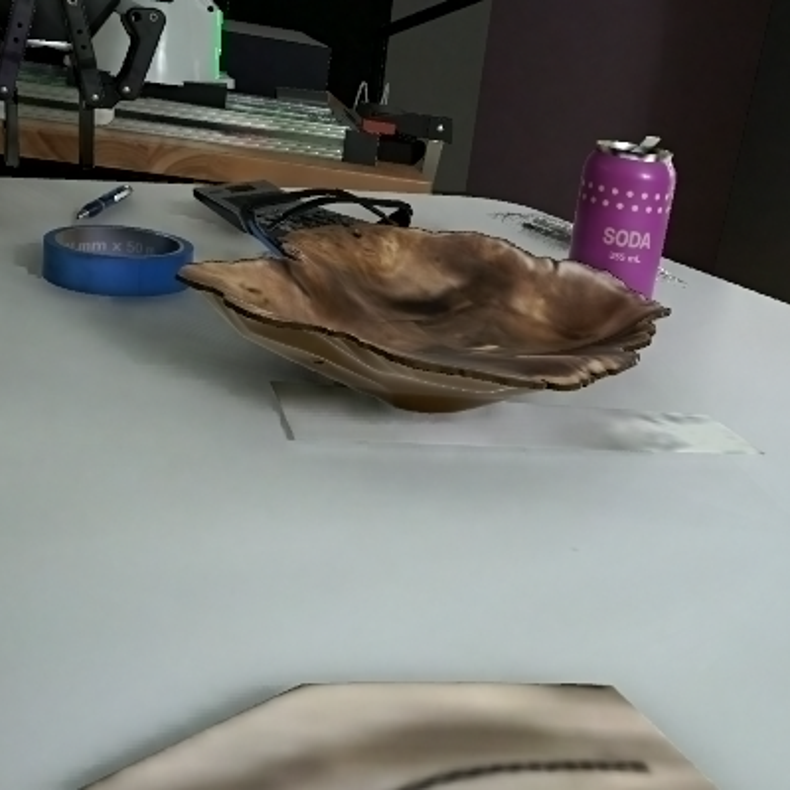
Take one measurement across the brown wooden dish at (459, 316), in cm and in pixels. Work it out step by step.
Physical span ≈ 22.9 cm
Edges: (207, 301), (651, 339)
Span in pixels = √((651 - 207)² + (339 - 301)²) = 446 px
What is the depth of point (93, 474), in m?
0.444
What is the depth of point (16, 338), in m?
0.584
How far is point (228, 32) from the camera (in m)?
1.547
